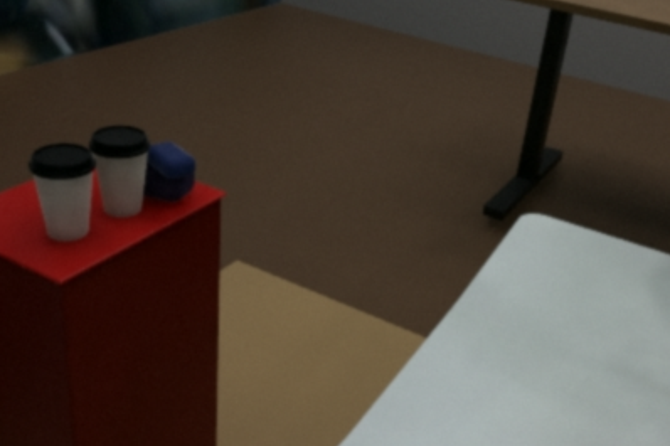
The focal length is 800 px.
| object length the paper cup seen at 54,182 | 13.2 centimetres |
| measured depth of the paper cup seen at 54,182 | 103.3 centimetres |
